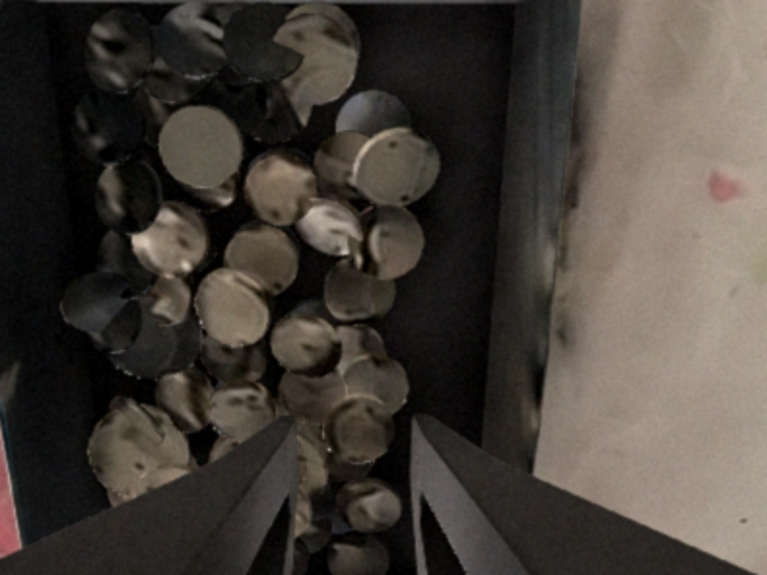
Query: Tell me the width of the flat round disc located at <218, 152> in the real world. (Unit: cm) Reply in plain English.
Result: Width-wise, the flat round disc located at <218, 152> comes in at 1.4 cm.
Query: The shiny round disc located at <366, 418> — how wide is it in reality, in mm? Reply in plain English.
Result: Side to side, the width of the shiny round disc located at <366, 418> is about 14 mm.
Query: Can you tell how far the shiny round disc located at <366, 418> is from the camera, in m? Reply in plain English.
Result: The shiny round disc located at <366, 418> lies at roughly 0.122 m from the camera.
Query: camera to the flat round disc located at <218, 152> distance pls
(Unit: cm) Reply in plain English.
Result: From where the picture was taken, the flat round disc located at <218, 152> is about 10.5 cm away.
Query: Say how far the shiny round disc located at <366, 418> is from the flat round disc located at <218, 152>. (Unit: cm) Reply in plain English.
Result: The actual distance between the shiny round disc located at <366, 418> and the flat round disc located at <218, 152> is close to 5.7 cm.
